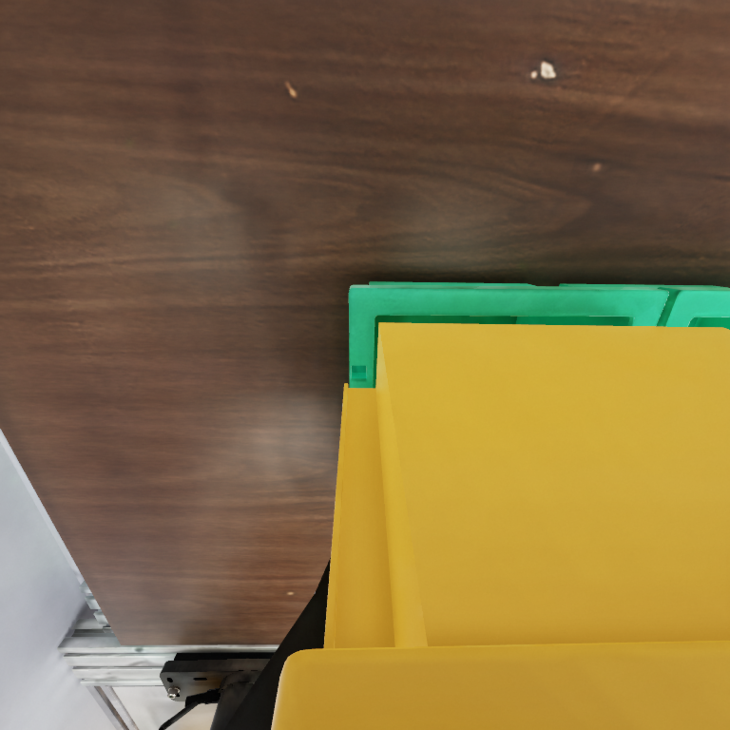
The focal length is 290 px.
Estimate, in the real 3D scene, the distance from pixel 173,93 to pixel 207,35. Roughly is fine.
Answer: 3cm
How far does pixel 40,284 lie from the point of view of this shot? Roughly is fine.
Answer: 18cm
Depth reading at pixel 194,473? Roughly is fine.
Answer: 24cm
